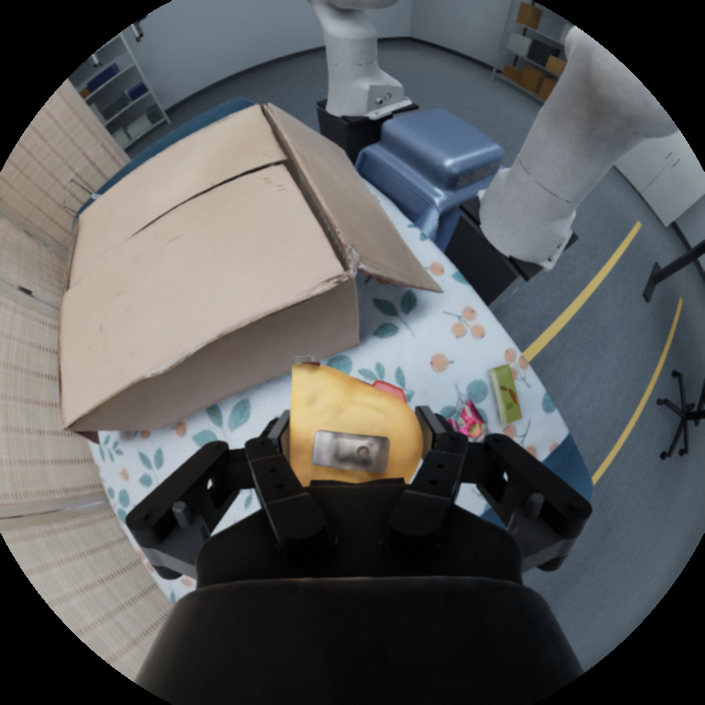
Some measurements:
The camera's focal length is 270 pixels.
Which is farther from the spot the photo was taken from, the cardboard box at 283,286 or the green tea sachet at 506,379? The green tea sachet
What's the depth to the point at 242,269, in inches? 7.1 inches
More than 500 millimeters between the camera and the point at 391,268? Nope
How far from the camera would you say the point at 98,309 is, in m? 0.182 meters
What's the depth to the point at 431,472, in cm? 7.4 centimeters
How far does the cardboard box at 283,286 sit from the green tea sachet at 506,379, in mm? 299 millimeters
